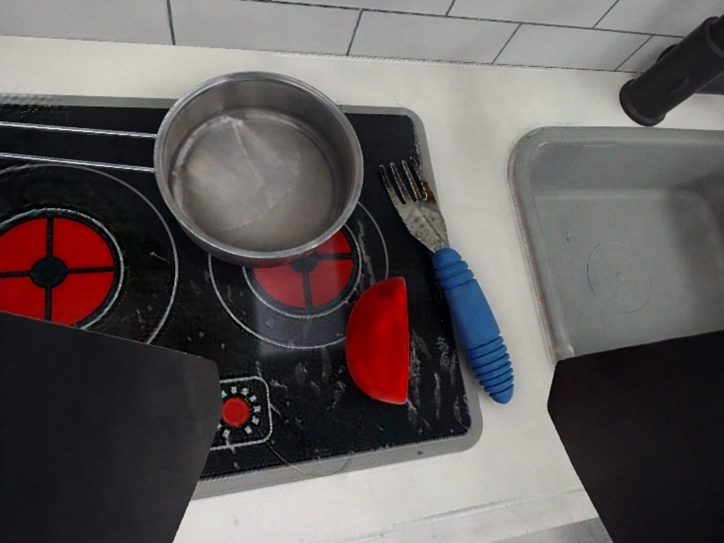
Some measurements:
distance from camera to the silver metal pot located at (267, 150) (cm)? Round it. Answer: 27 cm
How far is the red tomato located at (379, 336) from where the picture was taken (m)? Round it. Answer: 0.21 m
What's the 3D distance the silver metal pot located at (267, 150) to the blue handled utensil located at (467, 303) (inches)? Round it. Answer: 5 in
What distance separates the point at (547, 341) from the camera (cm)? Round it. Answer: 28 cm
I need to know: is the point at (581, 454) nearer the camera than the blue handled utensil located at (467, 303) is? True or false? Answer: True
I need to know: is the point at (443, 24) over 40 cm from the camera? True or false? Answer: False
